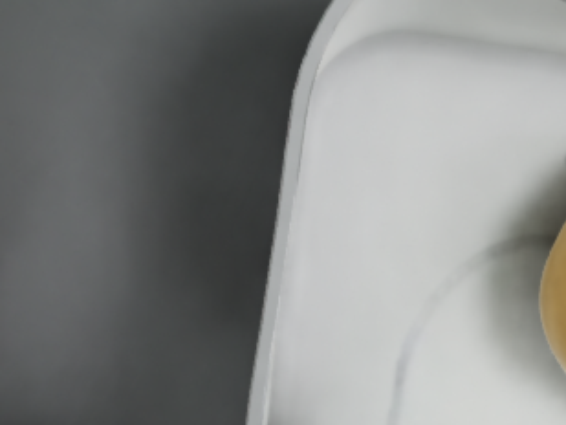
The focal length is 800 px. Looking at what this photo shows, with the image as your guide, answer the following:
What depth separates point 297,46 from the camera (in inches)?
9.71

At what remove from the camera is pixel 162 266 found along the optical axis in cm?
24.7

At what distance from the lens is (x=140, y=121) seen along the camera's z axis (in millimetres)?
242

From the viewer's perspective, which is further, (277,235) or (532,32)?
(532,32)

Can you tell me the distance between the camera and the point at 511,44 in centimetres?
24.7

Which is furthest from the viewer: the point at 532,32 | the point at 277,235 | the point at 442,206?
the point at 442,206

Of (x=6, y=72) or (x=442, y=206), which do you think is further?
(x=442, y=206)

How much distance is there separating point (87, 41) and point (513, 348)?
0.167m

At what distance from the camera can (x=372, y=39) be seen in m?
0.244

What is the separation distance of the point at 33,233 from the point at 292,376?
91 mm

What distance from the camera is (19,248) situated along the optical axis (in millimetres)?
240

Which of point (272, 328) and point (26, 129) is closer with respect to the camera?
point (272, 328)

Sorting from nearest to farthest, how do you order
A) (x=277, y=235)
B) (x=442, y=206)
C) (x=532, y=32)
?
(x=277, y=235) → (x=532, y=32) → (x=442, y=206)

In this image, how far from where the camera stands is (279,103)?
0.247 meters

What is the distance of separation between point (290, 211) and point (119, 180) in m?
0.099

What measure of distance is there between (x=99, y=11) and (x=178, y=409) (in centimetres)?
12.3

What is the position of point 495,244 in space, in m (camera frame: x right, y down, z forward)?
(0.070, 0.011, 0.259)

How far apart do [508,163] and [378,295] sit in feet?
0.196

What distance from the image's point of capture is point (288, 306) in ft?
0.821

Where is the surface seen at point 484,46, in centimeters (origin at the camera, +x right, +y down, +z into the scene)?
(6.2, -5.1, 24.9)

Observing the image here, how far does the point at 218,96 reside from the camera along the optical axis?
245mm

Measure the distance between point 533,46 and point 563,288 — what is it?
7.5cm

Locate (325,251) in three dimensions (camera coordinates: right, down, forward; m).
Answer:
(0.013, 0.013, 0.251)
